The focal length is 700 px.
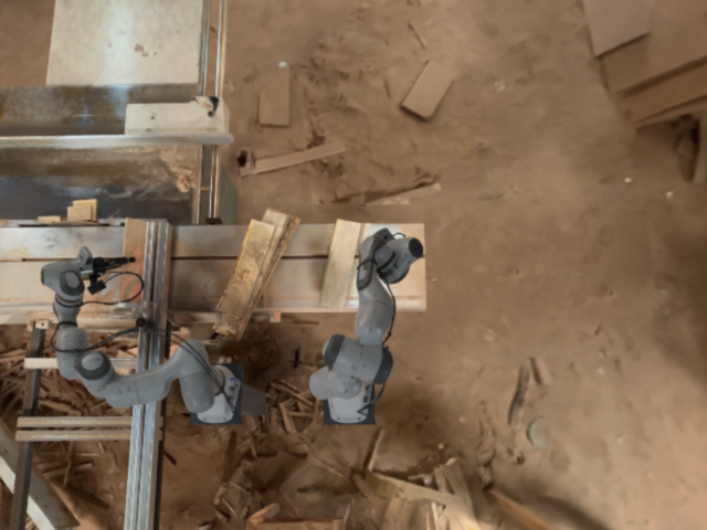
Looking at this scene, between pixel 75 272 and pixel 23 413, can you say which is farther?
pixel 23 413

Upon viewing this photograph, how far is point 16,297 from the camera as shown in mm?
2852

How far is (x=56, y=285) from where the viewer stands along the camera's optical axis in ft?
8.372

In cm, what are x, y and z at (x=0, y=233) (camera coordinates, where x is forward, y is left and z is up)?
(292.1, 148.3, 13.2)

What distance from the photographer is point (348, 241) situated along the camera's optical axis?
9.340 feet

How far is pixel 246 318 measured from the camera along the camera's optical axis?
2732 mm

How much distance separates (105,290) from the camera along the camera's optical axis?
2.846 meters

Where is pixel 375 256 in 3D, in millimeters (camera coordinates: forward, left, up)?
(2250, -70, 27)

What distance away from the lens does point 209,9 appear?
315.1 centimetres

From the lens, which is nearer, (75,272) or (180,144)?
(75,272)

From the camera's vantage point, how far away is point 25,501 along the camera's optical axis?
2.723m

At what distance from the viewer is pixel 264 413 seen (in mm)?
3534

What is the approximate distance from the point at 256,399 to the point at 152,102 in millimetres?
1441

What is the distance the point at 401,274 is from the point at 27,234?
64.88 inches

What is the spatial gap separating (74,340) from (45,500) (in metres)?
1.283

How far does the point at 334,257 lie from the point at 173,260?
670mm

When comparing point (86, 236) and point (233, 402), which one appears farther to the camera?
point (86, 236)
